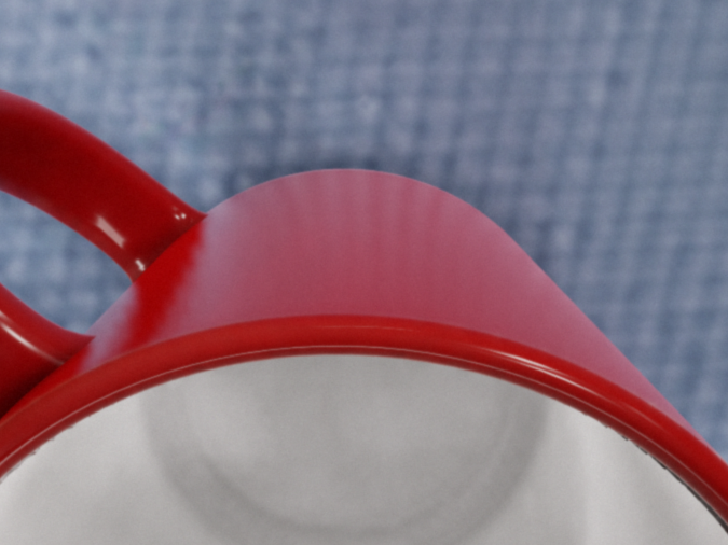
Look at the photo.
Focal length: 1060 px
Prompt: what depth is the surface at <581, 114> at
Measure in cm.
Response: 15.6 cm

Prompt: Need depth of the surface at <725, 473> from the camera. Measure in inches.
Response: 2.6 in

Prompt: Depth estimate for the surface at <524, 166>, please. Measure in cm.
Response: 15.7 cm

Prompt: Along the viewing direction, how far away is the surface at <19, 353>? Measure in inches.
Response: 3.0 in

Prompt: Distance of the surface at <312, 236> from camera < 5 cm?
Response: No

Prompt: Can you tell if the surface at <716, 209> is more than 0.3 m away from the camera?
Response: No

